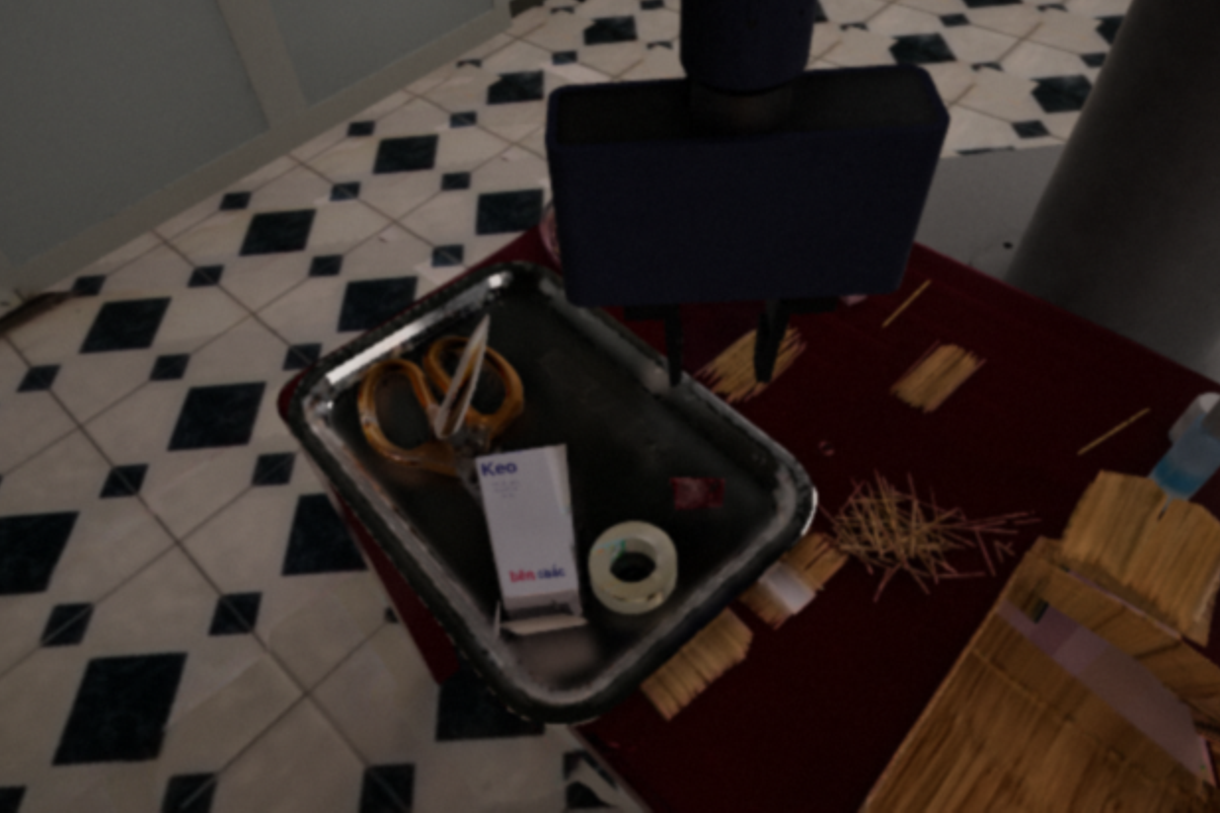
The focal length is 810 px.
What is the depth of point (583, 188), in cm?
31.6
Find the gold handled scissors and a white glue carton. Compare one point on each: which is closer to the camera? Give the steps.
Gold handled scissors: at (439, 458), depth ≈ 50.1 cm
White glue carton: at (547, 545), depth ≈ 44.9 cm
Depths: 44.9 < 50.1
Closer: white glue carton
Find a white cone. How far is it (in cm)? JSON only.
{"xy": [453, 399], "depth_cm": 49.2}
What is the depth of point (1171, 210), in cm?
58.9
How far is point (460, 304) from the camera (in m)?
0.593
